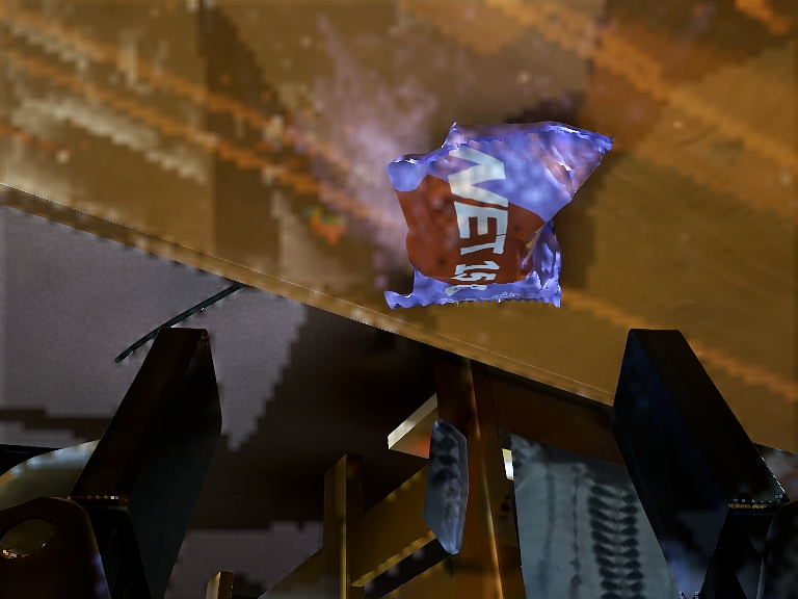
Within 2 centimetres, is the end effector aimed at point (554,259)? no
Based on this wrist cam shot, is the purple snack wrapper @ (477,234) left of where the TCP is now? no
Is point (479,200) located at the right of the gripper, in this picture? yes
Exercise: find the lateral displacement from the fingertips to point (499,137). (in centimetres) Roughly 1.7 centimetres right.
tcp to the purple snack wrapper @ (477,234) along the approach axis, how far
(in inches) 1.5 inches more.
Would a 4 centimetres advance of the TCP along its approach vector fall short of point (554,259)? yes
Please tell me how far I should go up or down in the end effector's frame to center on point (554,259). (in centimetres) The gripper should go 1.1 centimetres down.
